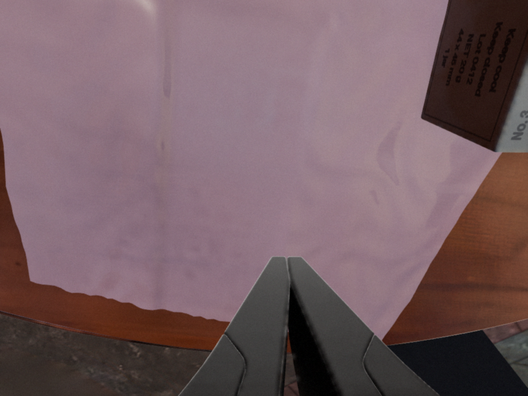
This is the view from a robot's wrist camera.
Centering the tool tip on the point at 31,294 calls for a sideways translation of 4.9 inches left.
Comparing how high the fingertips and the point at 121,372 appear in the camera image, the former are higher.
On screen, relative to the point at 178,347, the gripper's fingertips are higher.
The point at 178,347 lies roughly 4.8 inches from the fingertips.
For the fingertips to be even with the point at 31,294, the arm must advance 2.0 inches.
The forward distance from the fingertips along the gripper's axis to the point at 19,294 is 2.0 inches.
